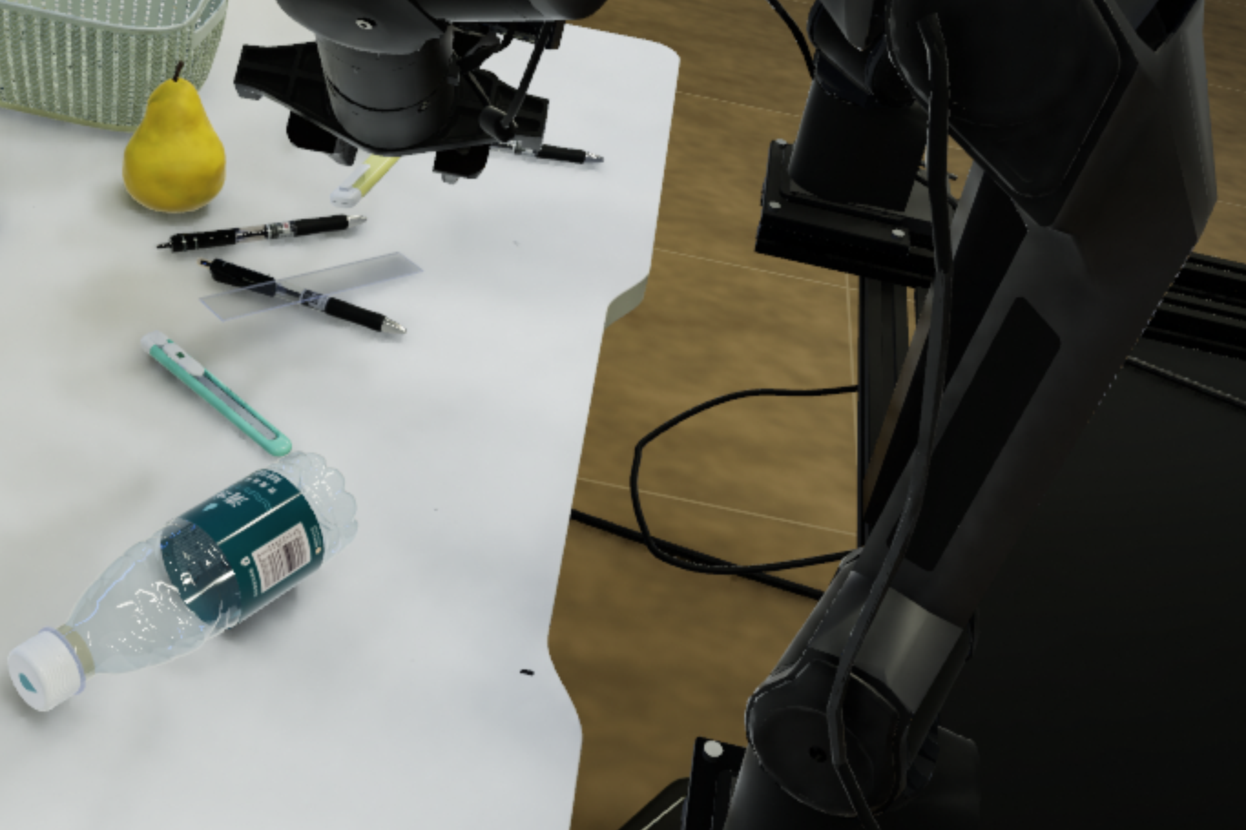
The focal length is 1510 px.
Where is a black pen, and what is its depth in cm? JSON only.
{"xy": [338, 221], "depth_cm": 105.0}
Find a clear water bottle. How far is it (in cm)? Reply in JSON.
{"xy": [108, 630], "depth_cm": 67.6}
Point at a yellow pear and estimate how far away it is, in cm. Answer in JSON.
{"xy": [177, 143], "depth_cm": 101.4}
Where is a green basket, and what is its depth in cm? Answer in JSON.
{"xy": [20, 59], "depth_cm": 108.3}
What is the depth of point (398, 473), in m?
0.860
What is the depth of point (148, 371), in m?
0.899
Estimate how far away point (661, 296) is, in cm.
240.0
